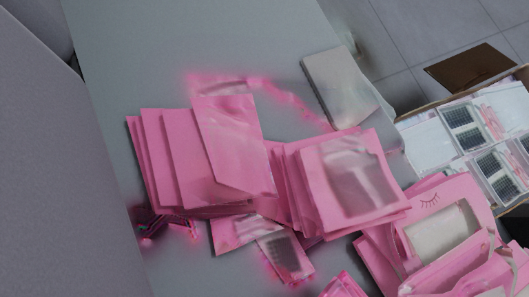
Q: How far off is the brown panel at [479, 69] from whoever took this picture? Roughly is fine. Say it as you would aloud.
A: Eighty-eight centimetres.
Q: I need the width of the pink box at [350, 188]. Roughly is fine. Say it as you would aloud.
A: Sixteen centimetres.
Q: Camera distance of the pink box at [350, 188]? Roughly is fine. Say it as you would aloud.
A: Forty-seven centimetres.
